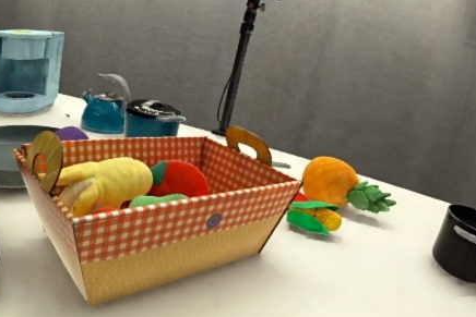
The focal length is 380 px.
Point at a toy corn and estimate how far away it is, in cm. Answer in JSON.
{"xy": [329, 220], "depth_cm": 51.9}
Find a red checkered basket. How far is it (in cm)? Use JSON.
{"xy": [257, 204], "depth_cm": 38.0}
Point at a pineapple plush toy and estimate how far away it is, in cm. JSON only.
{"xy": [338, 189], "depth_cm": 61.2}
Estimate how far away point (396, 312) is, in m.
0.383
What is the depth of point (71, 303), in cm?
29.8
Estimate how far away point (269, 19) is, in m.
1.320
